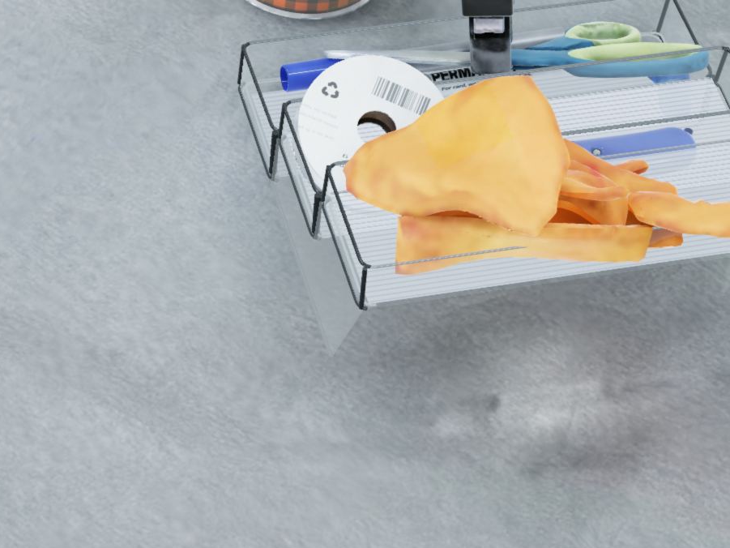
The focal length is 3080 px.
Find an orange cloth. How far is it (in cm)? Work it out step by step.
Pixel: (497, 146)
Edge pixels: (536, 84), (536, 248)
Size in pixels = 248 - 84 = 164 px
Actual size ~ 8.4 cm
Distance from the camera = focal length * actual size / size in pixels = 3080 * 8.4 / 164 = 157.8 cm
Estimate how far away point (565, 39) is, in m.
1.71
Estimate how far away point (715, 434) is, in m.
1.59
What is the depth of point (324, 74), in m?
1.60
